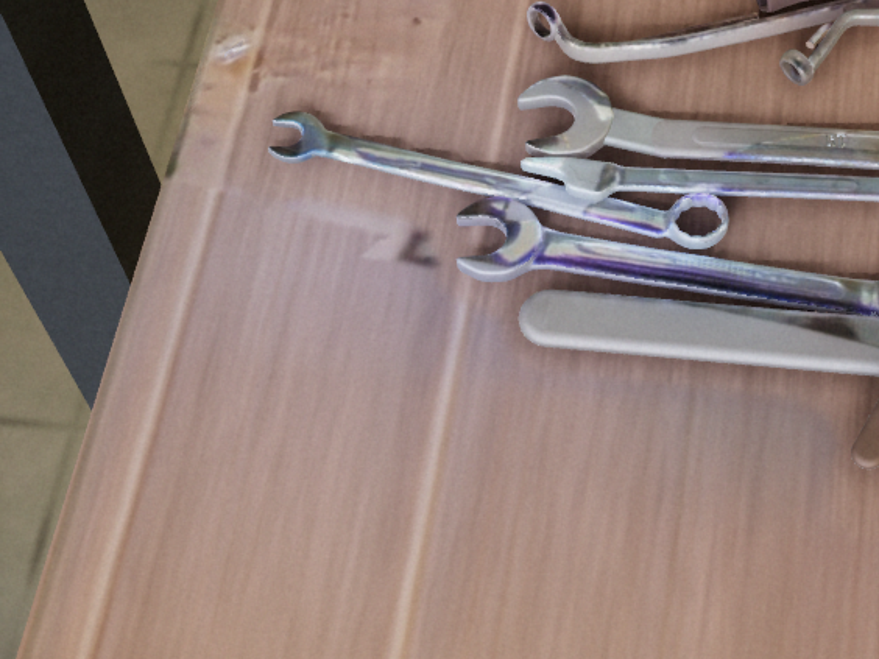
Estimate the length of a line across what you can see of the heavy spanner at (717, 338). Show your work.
Physical size ~ 1.8 cm
Endpoints: (716, 362), (721, 303)
Size in the image = sqrt((721 - 716)**2 + (362 - 303)**2) = 59 px
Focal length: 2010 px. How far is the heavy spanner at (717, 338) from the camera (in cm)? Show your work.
Depth = focal length * physical size / size in the image = 2010 * 1.8 / 59 = 61.3 cm
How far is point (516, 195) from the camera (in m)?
0.619
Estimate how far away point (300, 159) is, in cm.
63.3
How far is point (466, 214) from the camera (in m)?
0.614
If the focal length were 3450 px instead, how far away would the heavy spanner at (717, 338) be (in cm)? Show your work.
Depth = focal length * physical size / size in the image = 3450 * 1.8 / 59 = 105.3 cm
